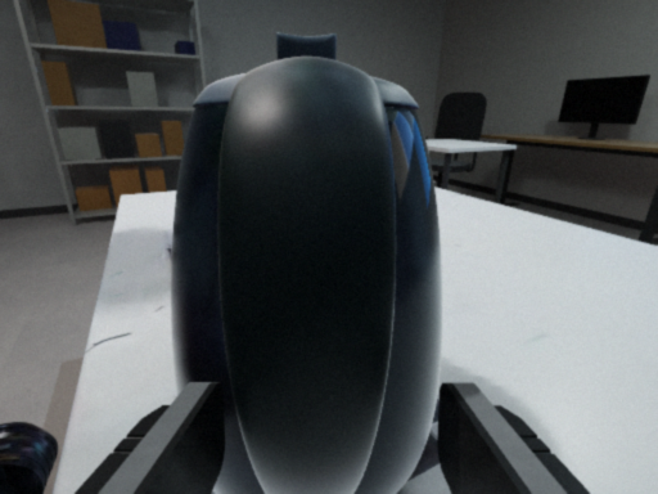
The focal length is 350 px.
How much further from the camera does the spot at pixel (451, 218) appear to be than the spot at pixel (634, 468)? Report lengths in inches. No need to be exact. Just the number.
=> 19
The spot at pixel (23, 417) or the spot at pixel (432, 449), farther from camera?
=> spot at pixel (23, 417)
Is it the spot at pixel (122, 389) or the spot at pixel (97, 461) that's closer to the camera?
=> spot at pixel (97, 461)
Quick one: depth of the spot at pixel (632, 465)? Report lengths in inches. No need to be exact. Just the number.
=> 8
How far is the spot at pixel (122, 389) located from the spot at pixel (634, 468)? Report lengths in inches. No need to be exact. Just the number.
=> 13
